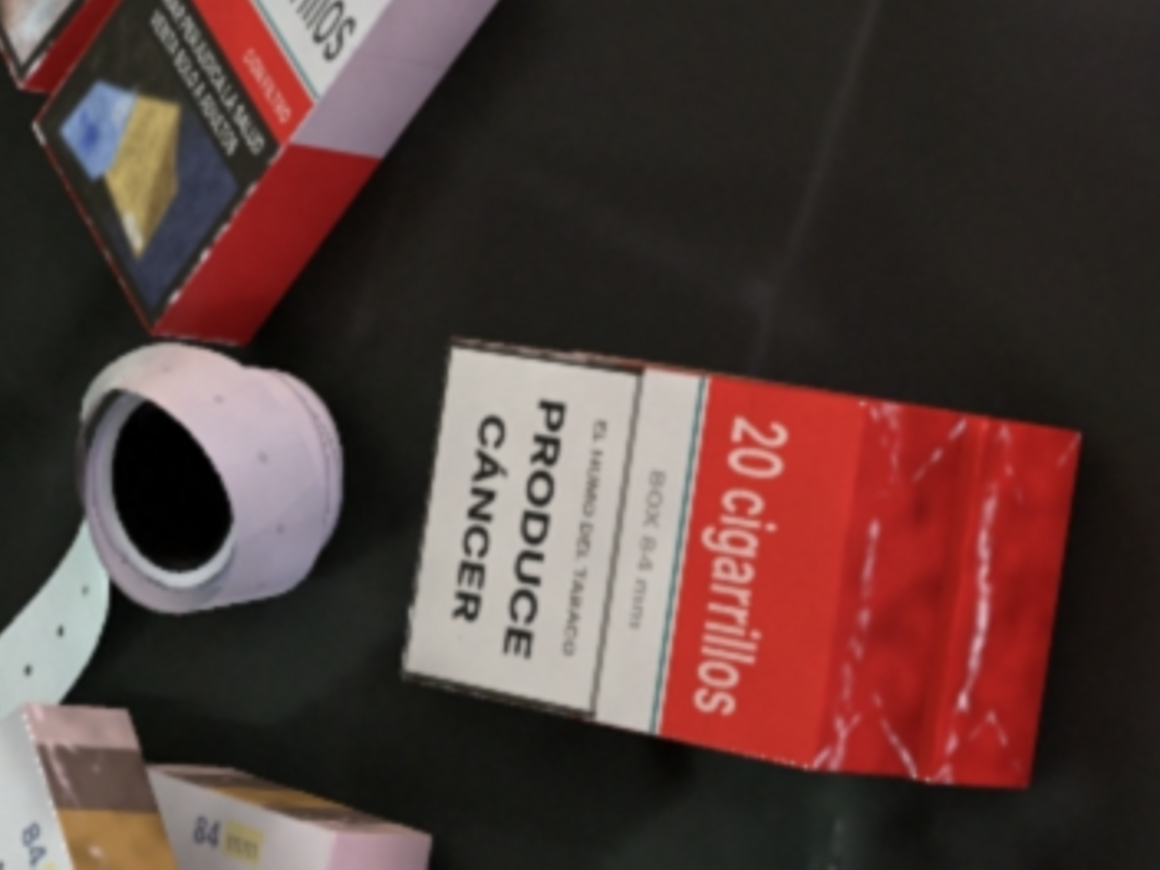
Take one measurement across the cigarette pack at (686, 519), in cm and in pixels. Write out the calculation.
Real size ~ 5.4 cm
Edges: (655, 734), (708, 376)
Size in pixels = sqrt((708 - 655)**2 + (734 - 376)**2) = 362 px
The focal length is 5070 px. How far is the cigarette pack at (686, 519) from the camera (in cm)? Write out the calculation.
Distance from the camera = focal length * real size / size in pixels = 5070 * 5.4 / 362 = 75.6 cm
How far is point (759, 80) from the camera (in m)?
0.826
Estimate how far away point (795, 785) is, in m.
0.803
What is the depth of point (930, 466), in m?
0.750
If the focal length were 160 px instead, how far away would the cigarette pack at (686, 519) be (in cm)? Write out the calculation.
Distance from the camera = focal length * real size / size in pixels = 160 * 5.4 / 362 = 2.4 cm
